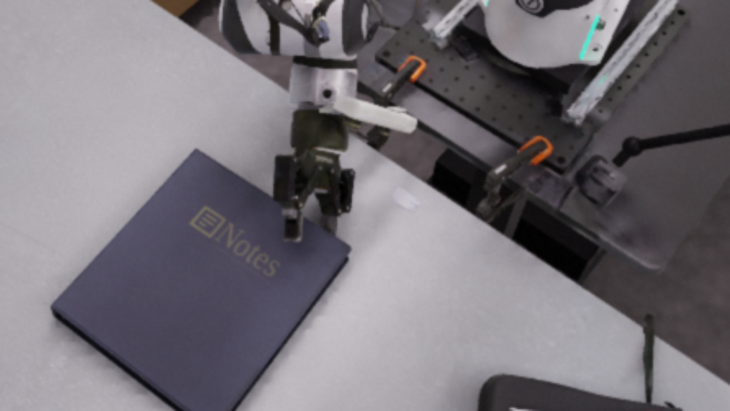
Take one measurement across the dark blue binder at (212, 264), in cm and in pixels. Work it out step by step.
True size ≈ 29.6 cm
Edge pixels: (130, 374), (267, 193)
Apparent size = √((267 − 130)² + (374 − 193)²) = 227 px
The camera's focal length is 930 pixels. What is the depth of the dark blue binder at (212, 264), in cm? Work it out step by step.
Distance from the camera = focal length × true size ÷ apparent size = 930 × 29.6 ÷ 227 = 121.3 cm
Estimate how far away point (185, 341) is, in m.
1.142
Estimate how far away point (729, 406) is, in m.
1.090
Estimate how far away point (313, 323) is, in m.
1.181
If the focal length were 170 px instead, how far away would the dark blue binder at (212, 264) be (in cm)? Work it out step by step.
Distance from the camera = focal length × true size ÷ apparent size = 170 × 29.6 ÷ 227 = 22.2 cm
